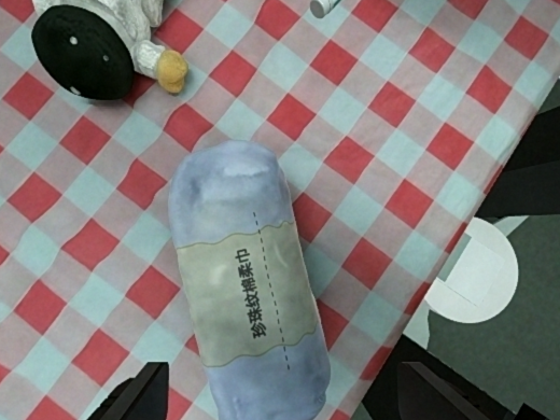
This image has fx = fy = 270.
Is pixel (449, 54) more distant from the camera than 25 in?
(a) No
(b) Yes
a

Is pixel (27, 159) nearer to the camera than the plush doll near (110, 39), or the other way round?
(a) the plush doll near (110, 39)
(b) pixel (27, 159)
a

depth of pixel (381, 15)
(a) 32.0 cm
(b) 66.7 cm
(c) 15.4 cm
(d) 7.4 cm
a

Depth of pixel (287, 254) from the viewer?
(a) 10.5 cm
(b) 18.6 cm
b

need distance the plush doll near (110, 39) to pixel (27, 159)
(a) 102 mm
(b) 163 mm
b

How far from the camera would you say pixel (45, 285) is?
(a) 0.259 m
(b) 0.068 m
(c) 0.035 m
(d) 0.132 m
a

